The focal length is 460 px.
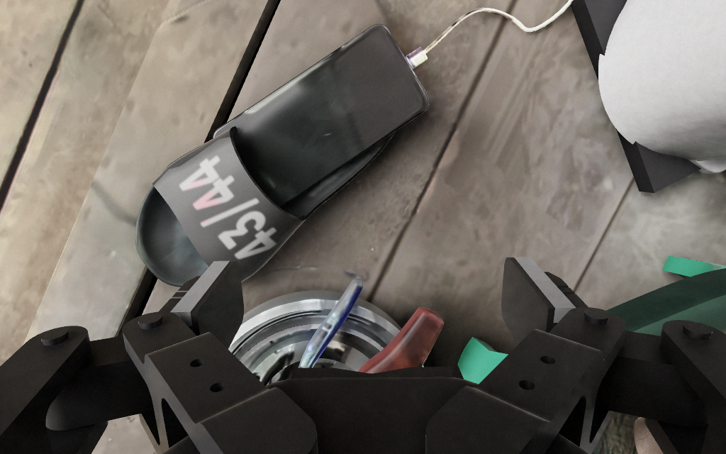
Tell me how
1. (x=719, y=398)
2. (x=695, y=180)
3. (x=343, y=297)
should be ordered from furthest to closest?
(x=695, y=180) → (x=343, y=297) → (x=719, y=398)

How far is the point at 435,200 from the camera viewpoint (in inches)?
15.21

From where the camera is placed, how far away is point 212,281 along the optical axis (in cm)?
12.9

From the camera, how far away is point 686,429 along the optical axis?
0.320ft

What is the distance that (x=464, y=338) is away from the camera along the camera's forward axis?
40.8 centimetres

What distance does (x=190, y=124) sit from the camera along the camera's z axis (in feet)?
1.17

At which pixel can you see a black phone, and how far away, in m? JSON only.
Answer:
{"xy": [356, 99], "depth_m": 0.334}

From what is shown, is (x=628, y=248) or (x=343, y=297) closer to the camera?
(x=343, y=297)

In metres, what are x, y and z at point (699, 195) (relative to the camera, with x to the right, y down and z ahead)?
(0.301, -0.028, 0.412)

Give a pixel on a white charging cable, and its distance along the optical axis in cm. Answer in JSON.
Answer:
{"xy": [422, 57], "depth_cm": 33.5}

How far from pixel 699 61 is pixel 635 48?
54 mm

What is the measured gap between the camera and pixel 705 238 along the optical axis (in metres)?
0.42

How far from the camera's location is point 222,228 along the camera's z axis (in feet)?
1.02

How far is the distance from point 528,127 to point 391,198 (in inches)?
5.12

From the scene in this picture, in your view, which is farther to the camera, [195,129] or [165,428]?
[195,129]

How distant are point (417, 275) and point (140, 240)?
21.9 cm

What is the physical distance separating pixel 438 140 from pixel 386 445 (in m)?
0.33

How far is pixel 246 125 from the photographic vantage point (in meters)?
0.33

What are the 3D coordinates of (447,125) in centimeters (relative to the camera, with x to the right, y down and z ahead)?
(6.9, -8.3, 37.8)
